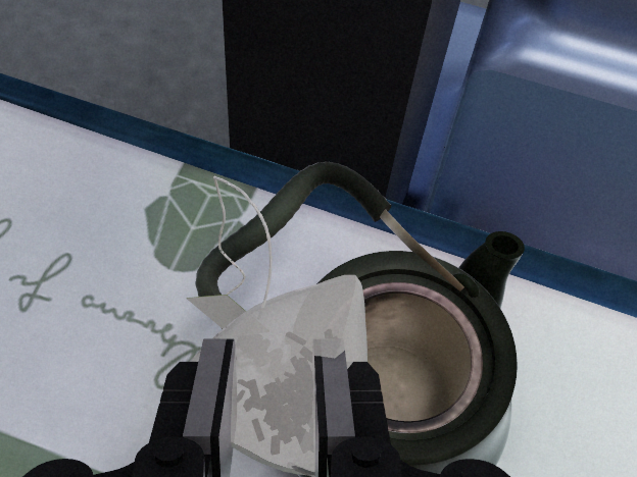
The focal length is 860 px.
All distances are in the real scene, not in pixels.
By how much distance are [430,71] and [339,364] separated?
0.518m

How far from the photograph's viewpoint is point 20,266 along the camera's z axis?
384 millimetres

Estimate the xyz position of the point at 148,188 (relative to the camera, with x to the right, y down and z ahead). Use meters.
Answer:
(-0.081, -0.024, 0.408)

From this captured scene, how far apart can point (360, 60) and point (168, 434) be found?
0.446 metres

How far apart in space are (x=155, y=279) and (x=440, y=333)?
0.131 metres

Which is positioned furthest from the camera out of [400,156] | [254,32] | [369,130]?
[400,156]

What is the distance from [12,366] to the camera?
0.361 m

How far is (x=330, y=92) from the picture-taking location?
61.9 cm

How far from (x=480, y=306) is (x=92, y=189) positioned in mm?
195

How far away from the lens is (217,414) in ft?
0.536

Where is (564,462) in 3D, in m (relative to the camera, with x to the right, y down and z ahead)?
(0.100, 0.091, 0.356)

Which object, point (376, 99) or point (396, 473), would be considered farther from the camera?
point (376, 99)

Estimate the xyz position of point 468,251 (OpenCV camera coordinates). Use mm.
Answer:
(69, 6, 402)

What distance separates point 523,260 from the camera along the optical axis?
40.1cm

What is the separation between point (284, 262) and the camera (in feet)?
1.288

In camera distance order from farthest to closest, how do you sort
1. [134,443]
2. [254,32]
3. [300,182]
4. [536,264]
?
[254,32] → [536,264] → [134,443] → [300,182]

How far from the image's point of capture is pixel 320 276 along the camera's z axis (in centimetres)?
39.0

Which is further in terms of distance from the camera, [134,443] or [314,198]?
[314,198]

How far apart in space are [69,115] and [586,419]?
0.916 ft

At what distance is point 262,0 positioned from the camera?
1.860 feet

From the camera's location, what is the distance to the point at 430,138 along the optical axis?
96.4 centimetres

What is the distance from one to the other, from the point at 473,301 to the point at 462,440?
0.052 m
